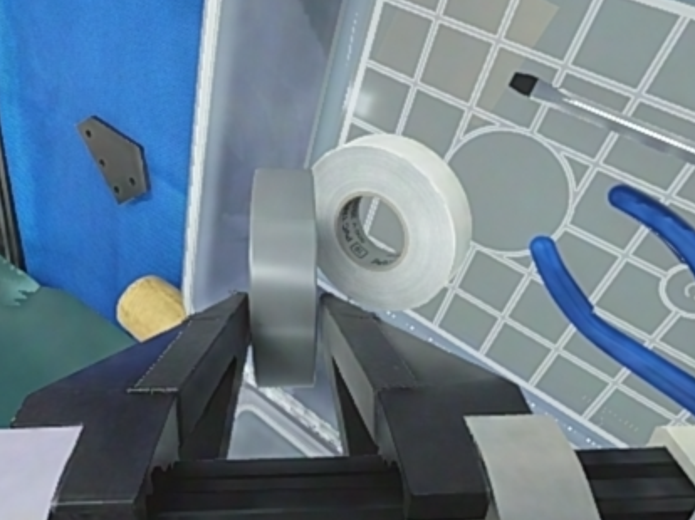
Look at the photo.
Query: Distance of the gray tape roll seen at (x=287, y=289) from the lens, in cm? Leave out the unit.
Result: 14.7
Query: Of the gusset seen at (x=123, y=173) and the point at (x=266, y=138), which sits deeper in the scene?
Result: gusset seen at (x=123, y=173)
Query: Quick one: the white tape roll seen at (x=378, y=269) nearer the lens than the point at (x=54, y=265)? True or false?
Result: true
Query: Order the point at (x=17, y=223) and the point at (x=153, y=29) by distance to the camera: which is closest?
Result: point at (x=153, y=29)
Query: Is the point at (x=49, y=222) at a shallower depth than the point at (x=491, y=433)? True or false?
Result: false
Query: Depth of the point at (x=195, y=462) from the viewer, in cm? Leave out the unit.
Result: 8.5
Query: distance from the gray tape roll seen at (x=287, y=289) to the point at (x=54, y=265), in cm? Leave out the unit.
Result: 37.5
